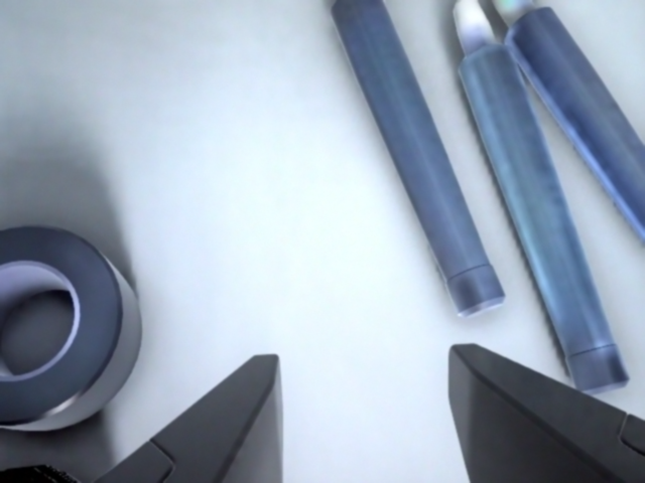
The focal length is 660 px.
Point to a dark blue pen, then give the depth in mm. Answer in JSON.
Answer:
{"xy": [402, 112], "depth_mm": 186}

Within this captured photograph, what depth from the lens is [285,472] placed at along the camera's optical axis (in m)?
0.169

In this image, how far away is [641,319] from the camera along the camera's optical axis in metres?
0.186

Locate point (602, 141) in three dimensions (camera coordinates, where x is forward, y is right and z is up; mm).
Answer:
(188, 80, 29)

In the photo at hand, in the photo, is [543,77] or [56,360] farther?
[543,77]

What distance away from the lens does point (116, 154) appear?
19.6 cm

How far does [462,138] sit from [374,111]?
3.0 cm

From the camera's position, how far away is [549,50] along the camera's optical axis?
19.5 cm

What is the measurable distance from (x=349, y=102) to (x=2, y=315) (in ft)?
0.381

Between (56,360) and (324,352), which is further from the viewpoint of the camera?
(324,352)

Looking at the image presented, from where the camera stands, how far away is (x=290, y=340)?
18.0 cm

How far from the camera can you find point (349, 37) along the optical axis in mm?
197

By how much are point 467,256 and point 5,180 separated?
0.133 m

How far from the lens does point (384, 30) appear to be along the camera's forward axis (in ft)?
0.637

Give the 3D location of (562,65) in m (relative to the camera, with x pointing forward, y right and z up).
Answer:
(0.193, 0.070, 0.051)

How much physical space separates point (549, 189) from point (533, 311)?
3.4 centimetres

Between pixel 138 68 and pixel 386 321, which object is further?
pixel 138 68

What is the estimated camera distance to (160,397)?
174mm
